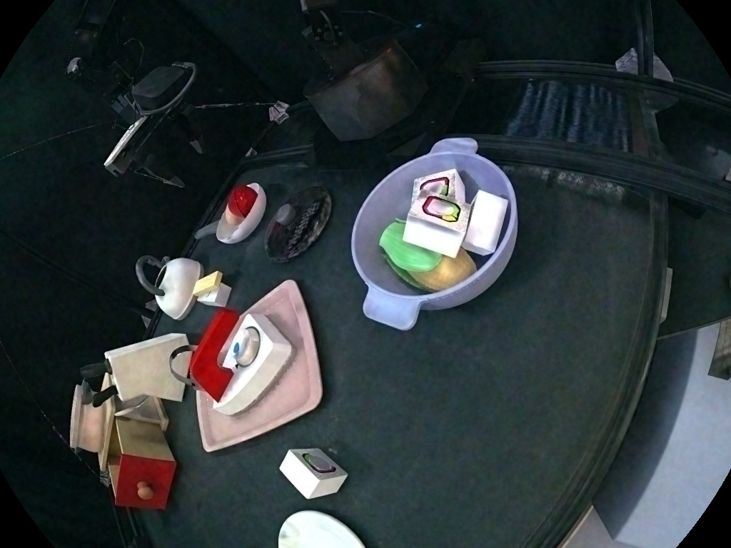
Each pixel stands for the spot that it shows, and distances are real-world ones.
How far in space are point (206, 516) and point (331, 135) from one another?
1.751 ft

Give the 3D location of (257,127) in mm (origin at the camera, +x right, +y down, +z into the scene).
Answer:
(-274, -372, 623)

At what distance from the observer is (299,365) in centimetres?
25.8

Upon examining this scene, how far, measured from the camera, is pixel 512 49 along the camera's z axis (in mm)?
289

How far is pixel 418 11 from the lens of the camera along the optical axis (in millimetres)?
312

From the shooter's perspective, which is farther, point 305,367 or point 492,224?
point 305,367

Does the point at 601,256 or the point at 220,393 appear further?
the point at 220,393

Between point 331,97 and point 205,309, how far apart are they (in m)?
0.370

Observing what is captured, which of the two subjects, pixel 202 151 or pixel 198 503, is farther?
pixel 202 151

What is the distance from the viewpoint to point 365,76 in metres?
0.230

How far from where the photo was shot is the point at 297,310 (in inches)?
10.92

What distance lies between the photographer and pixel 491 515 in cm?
12.2

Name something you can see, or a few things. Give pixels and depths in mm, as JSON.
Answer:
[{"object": "dark round kitchenware", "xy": [314, 212], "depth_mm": 332}, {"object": "white kettle", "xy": [184, 275], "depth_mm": 440}]

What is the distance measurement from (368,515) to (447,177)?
0.264m

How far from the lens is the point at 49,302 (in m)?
0.343

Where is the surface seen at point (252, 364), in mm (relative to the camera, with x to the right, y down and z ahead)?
(-111, 88, 255)

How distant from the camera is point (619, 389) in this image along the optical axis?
0.379ft

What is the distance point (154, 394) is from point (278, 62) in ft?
2.188
